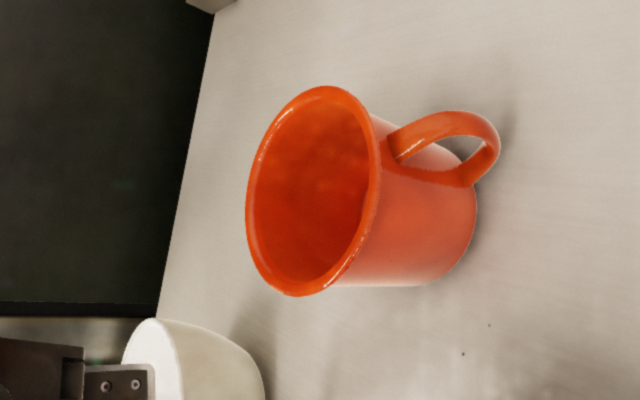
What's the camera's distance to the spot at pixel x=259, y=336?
~0.331 m
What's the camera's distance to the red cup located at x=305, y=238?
~0.229 m
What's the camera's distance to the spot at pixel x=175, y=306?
~0.462 m
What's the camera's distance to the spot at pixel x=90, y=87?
~0.501 m
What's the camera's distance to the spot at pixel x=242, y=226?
~0.378 m
